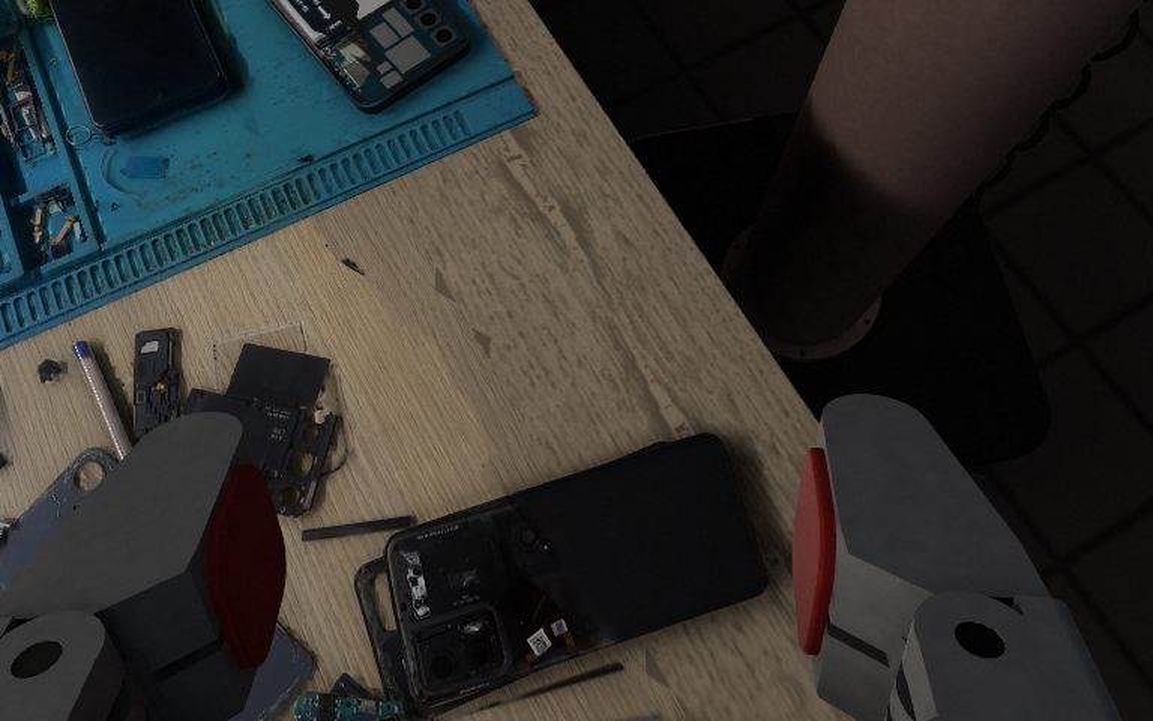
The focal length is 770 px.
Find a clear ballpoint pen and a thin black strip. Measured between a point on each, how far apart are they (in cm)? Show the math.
Clear ballpoint pen: pixel (105, 400), depth ≈ 36.9 cm
Thin black strip: pixel (343, 532), depth ≈ 35.3 cm
Offset across the image ≈ 13.2 cm
Depth offset = 36.9 - 35.3 = 1.6 cm
Distance = sqrt(offset across the image^2 + depth offset^2) = sqrt(13.2^2 + 1.6^2) = 13.3 cm
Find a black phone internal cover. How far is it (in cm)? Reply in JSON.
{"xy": [282, 376], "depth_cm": 37.7}
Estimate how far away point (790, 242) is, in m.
0.726
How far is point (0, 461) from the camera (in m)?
0.365
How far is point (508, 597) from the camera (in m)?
0.334
